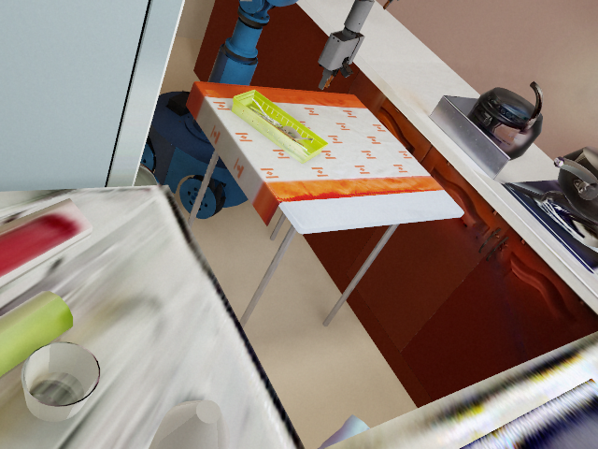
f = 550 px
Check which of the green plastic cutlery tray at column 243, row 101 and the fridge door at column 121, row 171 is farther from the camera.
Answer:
The green plastic cutlery tray
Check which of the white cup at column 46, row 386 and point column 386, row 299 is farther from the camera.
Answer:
Point column 386, row 299
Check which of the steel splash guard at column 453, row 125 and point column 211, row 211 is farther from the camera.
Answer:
Point column 211, row 211
